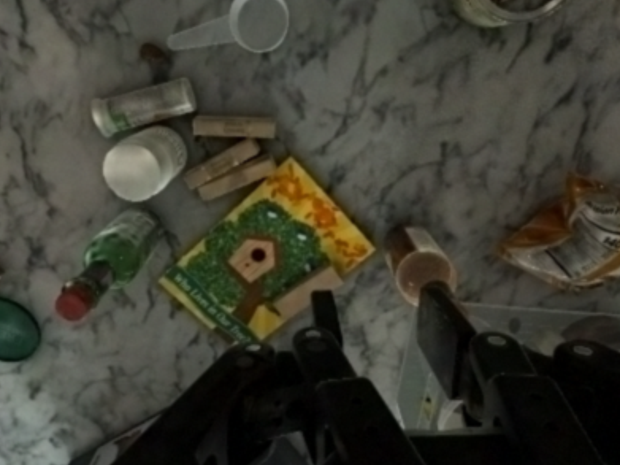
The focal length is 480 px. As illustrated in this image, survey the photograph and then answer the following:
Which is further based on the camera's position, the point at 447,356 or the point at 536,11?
the point at 536,11

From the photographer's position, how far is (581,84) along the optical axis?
1.520 ft

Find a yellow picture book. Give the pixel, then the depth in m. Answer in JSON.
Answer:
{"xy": [225, 283], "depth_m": 0.505}

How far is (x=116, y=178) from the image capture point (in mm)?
378

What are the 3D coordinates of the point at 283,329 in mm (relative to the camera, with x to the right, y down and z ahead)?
(-32, 111, 535)

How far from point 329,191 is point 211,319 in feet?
0.625

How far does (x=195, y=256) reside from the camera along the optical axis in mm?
494

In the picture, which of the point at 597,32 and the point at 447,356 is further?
the point at 597,32

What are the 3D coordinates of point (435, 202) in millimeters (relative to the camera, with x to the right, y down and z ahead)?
(123, -28, 494)

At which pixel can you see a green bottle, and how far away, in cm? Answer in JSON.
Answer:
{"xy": [113, 269], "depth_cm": 37.7}

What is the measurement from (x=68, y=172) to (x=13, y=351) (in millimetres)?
235

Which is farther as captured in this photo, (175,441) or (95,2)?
(95,2)

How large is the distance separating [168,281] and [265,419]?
16.23 inches

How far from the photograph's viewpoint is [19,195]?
18.72 inches

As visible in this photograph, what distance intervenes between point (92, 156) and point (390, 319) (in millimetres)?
357

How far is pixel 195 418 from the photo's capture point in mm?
92

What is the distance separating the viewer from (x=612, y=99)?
0.469 m

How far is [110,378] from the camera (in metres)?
0.551

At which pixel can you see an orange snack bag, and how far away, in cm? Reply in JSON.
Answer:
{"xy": [562, 242], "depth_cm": 46.5}

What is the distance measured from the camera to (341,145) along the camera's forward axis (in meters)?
0.472

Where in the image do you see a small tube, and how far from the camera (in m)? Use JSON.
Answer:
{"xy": [127, 105], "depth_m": 0.424}
